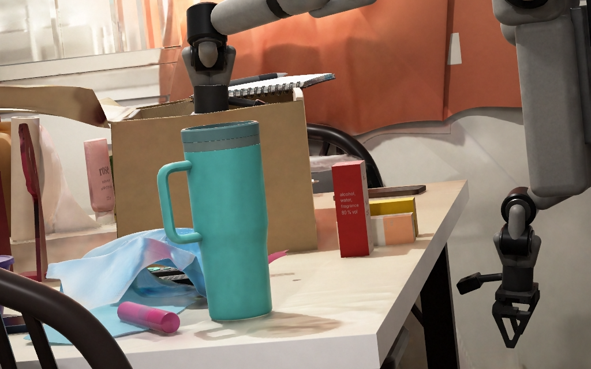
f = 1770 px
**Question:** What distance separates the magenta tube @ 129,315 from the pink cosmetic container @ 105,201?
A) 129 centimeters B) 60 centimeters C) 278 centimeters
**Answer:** A

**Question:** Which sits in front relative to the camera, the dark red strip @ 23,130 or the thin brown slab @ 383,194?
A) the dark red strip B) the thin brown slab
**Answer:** A

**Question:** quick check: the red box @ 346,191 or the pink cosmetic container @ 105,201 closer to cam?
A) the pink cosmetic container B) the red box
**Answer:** B

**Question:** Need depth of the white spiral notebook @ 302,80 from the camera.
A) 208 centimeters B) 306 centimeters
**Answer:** B

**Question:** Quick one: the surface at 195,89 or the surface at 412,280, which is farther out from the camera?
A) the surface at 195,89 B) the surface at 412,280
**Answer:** A

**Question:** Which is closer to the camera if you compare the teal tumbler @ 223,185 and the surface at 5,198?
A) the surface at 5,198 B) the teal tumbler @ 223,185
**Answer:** B

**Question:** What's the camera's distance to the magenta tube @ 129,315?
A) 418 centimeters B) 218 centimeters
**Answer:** B

